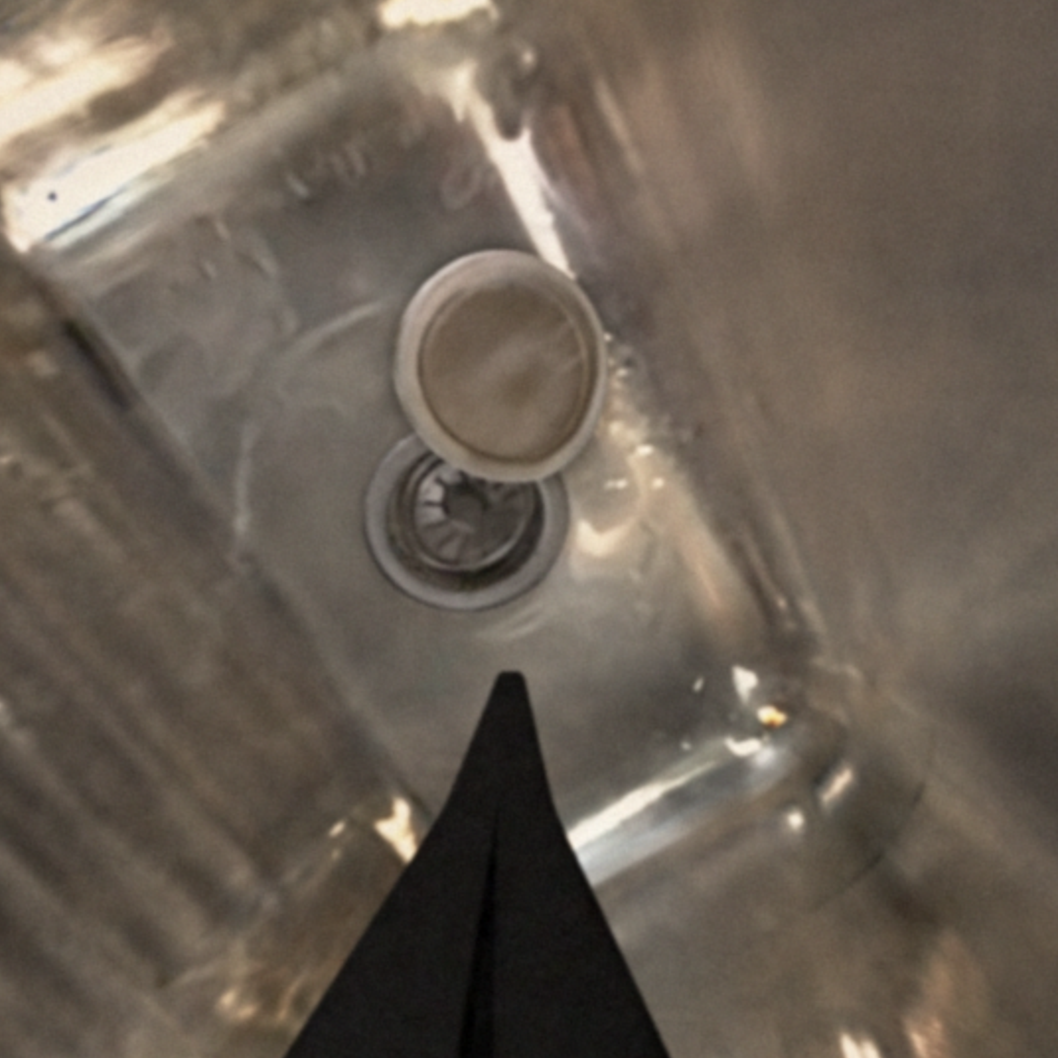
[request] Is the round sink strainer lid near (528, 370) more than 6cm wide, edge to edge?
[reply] yep
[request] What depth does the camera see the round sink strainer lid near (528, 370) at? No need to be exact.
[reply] roughly 26cm
